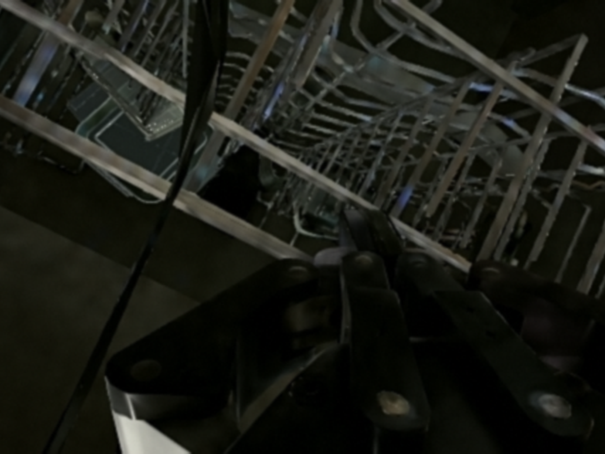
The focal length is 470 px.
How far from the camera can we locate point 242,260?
72.4 centimetres

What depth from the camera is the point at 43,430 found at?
231 mm

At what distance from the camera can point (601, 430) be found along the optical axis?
81 millimetres

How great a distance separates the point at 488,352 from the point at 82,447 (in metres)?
0.22

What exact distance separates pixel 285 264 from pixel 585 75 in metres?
0.59

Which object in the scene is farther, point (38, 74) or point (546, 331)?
point (38, 74)

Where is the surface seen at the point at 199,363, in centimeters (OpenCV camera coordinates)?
(-2.0, 2.6, 8.9)

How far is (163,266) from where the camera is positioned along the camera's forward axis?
0.70 m

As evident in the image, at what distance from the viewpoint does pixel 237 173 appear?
0.69 m

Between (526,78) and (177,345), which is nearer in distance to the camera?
(177,345)

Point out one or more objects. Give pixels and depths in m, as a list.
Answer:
- dishwasher rack (312,47): 0.193 m

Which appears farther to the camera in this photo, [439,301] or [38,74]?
[38,74]

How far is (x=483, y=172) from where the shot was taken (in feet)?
2.19

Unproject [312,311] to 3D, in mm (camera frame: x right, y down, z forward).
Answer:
(3, 22, 125)

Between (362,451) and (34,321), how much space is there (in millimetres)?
342

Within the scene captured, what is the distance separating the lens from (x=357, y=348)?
88 mm

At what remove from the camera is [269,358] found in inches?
4.50

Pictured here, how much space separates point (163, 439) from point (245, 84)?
0.12 meters
